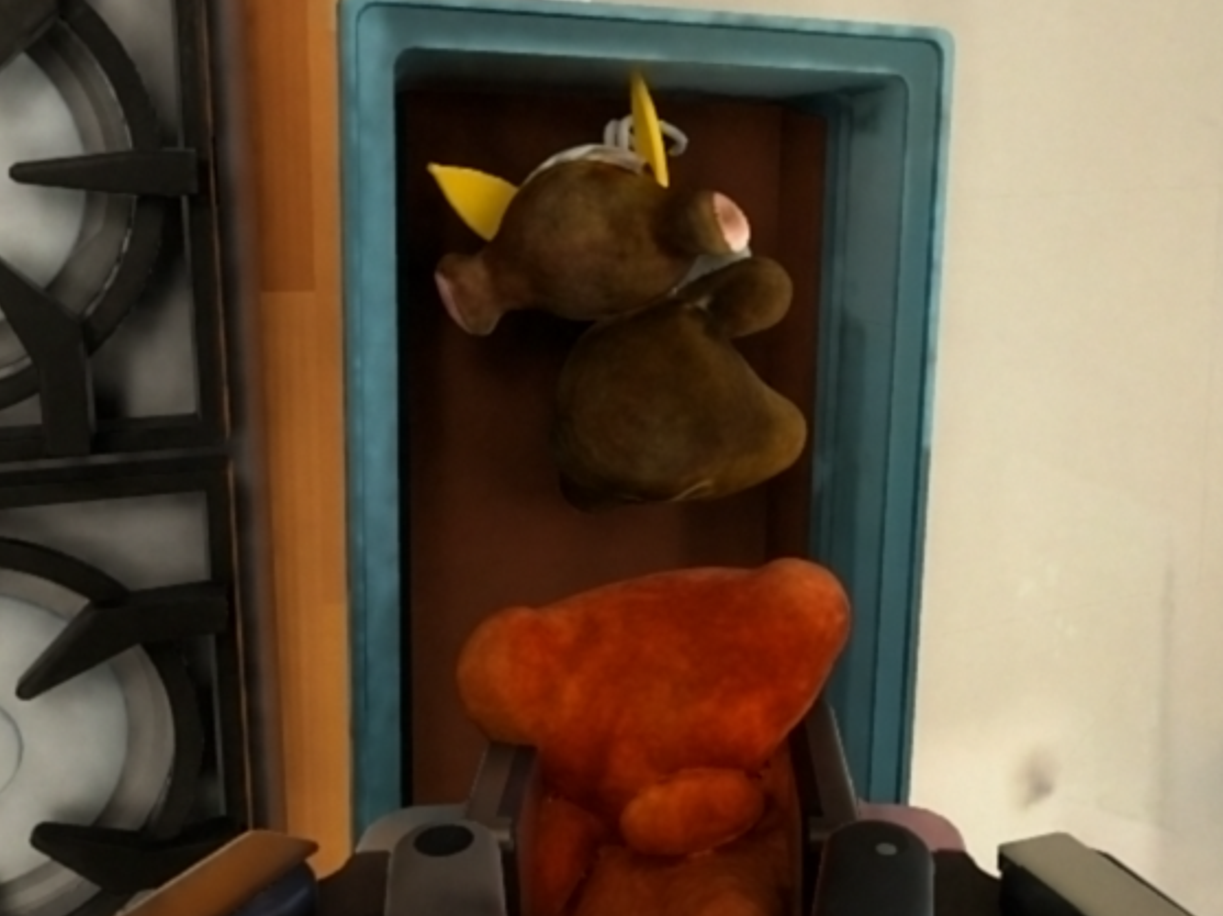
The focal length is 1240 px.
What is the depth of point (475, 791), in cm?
15.2
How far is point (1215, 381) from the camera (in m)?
1.232
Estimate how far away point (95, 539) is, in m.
0.317
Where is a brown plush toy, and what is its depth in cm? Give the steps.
Pixel: (708, 416)
Opposite edges: (539, 167), (740, 489)
Size in the image = sqrt((740 - 539)^2 + (489 - 167)^2) = 380 px
Actual size ≈ 6.2 cm
Depth = focal length * actual size / size in the image = 1240 * 6.2 / 380 = 20.2 cm
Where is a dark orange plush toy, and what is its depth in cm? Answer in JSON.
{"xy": [675, 655], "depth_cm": 16.4}
